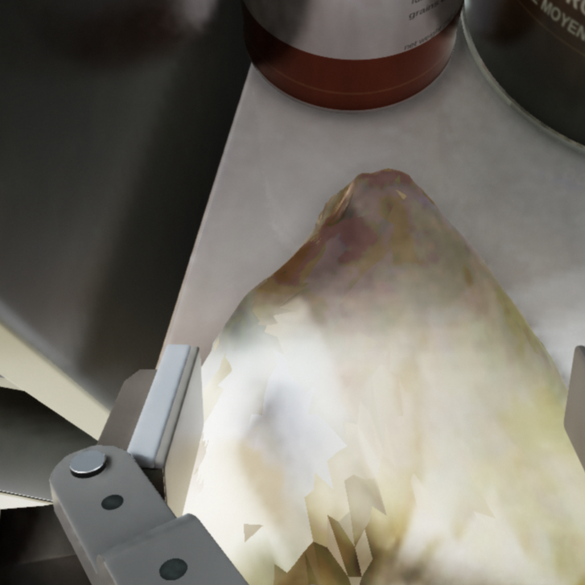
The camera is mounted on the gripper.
What distance is the spot at x=396, y=12 from the camera at? [m] Roughly is fine. Format: JSON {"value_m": 0.22}
What is the distance between the camera and the spot at x=489, y=100? [m] Roughly is fine. Format: JSON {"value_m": 0.27}
Tell me how far it is between the spot at x=323, y=231 and the spot at x=384, y=530. [m] Roughly is fine. Format: JSON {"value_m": 0.08}
Find which of the spot at x=384, y=530 and the spot at x=179, y=169 lies farther from the camera. Format: JSON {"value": "spot at x=179, y=169"}
